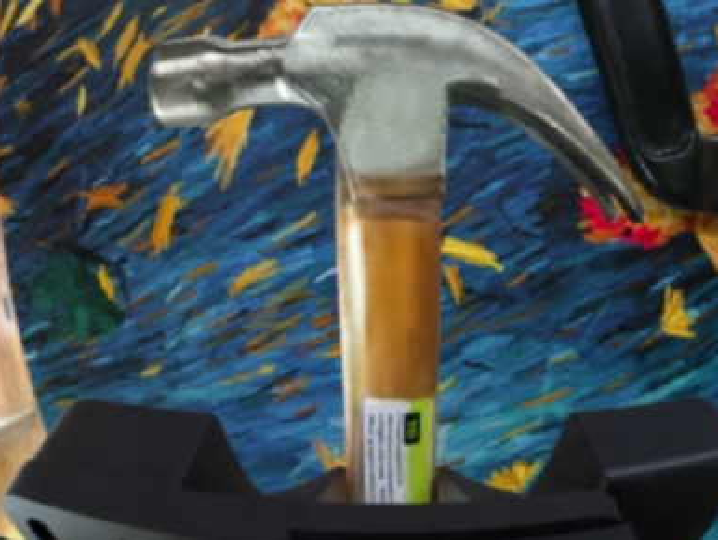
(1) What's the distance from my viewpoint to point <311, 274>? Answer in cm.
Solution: 23.4 centimetres
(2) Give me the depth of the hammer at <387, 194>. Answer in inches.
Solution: 4.7 inches
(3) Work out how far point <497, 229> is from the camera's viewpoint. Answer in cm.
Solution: 22.6 centimetres
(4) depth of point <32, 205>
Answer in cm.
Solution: 24.4 centimetres
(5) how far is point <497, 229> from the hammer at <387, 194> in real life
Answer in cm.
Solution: 12.2 centimetres
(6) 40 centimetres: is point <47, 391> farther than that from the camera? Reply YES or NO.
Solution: NO
